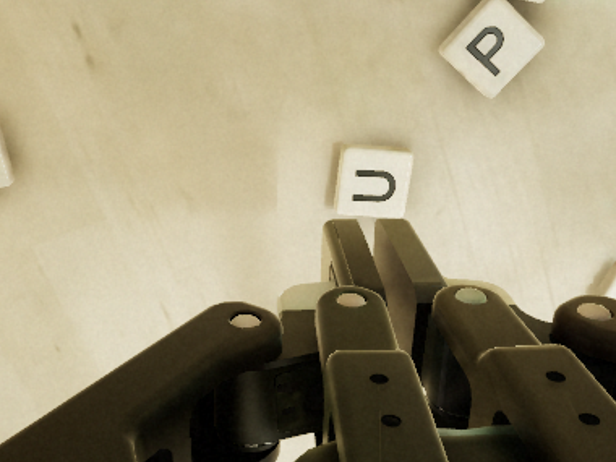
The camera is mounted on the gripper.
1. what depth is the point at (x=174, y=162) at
approximately 203 millimetres
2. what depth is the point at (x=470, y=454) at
approximately 96 millimetres
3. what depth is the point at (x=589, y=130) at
approximately 212 millimetres
